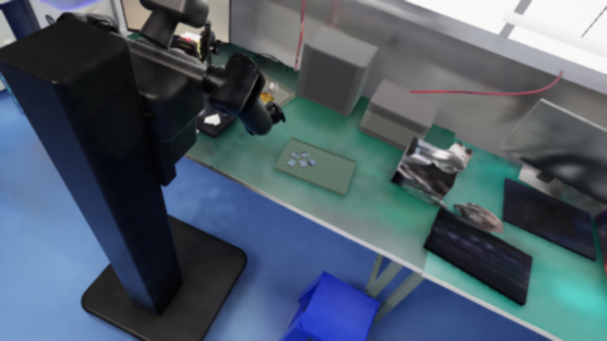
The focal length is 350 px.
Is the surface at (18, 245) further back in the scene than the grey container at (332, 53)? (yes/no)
yes
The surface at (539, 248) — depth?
approximately 1.41m
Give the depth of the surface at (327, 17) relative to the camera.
approximately 1.84m
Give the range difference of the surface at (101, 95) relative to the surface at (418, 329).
approximately -1.22m
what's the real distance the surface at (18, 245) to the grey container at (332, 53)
approximately 1.91m
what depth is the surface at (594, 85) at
approximately 1.53m
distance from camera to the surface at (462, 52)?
approximately 1.67m
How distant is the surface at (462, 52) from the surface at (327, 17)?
approximately 0.70m
